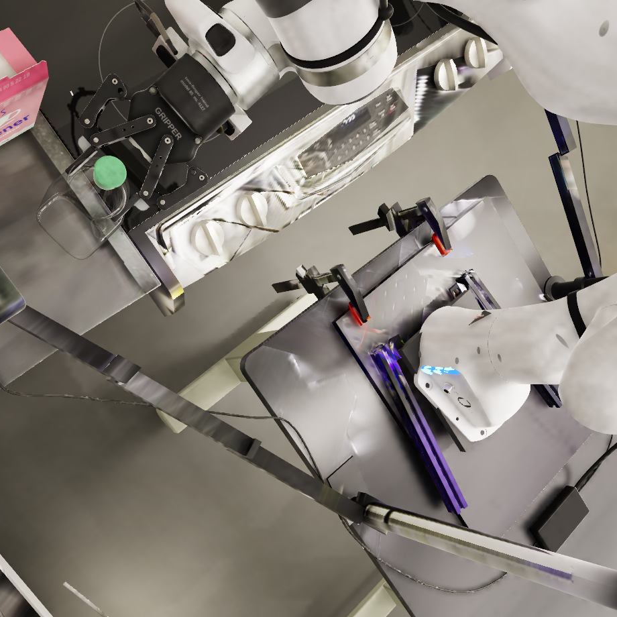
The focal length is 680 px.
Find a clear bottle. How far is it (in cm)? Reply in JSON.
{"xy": [86, 206], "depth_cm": 66.7}
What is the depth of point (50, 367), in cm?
172.0
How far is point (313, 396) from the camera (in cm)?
103.9
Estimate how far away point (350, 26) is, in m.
0.57
